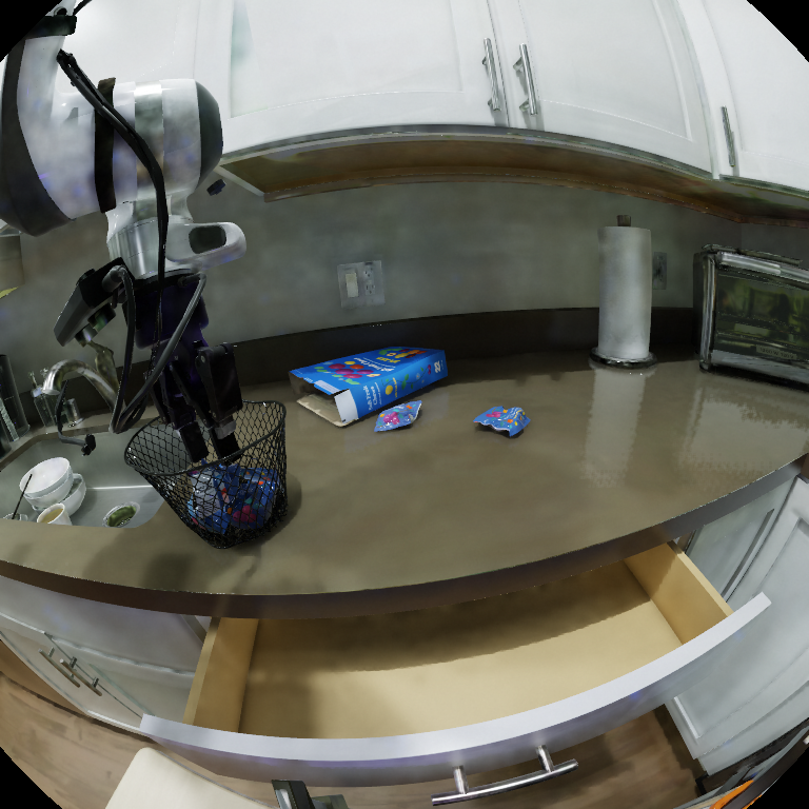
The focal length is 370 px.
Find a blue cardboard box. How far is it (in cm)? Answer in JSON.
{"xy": [380, 385], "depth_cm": 59.9}
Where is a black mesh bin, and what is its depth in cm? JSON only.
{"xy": [188, 524], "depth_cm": 32.7}
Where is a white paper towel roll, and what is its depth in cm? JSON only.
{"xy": [627, 280], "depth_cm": 64.8}
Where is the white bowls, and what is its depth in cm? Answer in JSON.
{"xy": [56, 472], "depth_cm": 64.5}
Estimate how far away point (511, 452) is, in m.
0.457
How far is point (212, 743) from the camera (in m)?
0.166
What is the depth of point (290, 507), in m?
0.389
